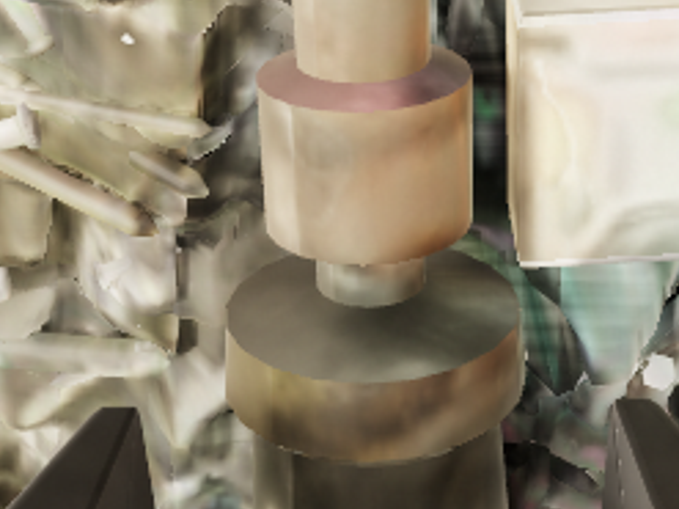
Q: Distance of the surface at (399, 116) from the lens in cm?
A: 9.7
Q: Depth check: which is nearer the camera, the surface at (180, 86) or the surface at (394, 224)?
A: surface at (394, 224)
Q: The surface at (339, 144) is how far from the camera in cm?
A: 9.7
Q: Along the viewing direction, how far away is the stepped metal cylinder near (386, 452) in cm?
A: 10.3
